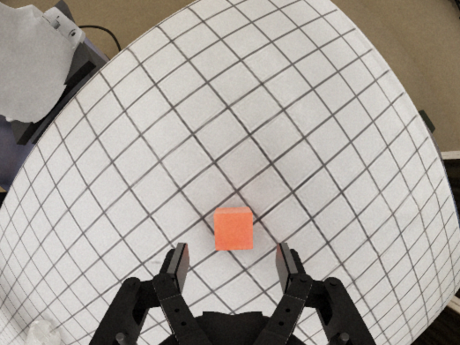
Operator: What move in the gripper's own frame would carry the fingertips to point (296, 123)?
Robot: 2.8 inches right, 3.6 inches up, 3.9 inches forward
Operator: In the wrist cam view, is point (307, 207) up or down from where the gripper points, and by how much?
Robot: 0.1 inches up
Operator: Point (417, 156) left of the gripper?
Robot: no
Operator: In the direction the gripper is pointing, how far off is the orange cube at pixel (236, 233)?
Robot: approx. 1.2 inches
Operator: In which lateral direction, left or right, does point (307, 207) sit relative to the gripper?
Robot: right
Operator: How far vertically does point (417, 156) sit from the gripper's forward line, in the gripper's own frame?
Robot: 2.5 inches up
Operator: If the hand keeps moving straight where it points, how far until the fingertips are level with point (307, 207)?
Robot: approx. 2.8 inches
